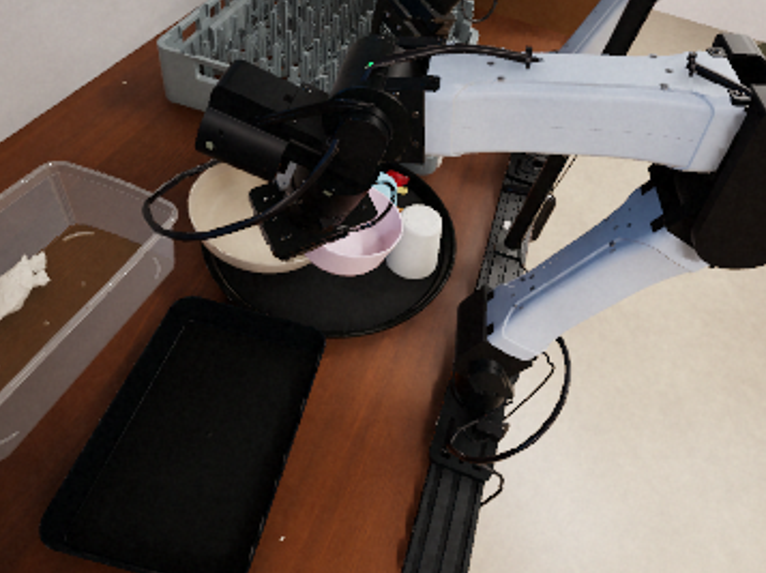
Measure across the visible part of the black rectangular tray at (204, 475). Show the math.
Actual size ≈ 18.6 cm
Opposite edges: (105, 412), (282, 471)
Size in pixels = √((282 − 105)² + (471 − 412)²) = 187 px
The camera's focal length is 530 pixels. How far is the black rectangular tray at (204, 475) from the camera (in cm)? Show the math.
Depth = focal length × actual size ÷ size in pixels = 530 × 18.6 ÷ 187 = 52.7 cm
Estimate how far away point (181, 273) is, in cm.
68.8
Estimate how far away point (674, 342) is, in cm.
168.3
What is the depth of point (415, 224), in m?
0.690
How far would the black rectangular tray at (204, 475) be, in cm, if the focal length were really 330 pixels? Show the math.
Depth = focal length × actual size ÷ size in pixels = 330 × 18.6 ÷ 187 = 32.8 cm
